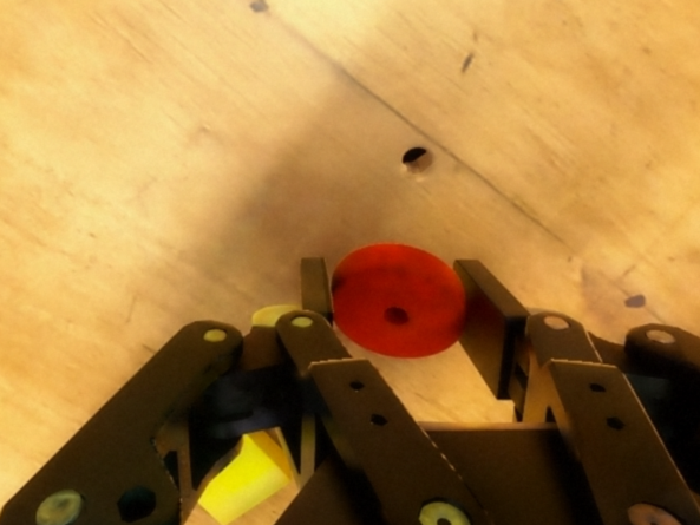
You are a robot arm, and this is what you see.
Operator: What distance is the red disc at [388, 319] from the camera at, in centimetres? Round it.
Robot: 16 cm
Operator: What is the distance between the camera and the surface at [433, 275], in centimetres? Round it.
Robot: 15 cm
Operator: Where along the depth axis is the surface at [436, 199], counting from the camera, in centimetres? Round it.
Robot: 19 cm
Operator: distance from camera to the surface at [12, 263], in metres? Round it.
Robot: 0.18 m
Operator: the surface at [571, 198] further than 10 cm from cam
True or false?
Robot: true
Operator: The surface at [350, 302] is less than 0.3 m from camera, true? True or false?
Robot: true
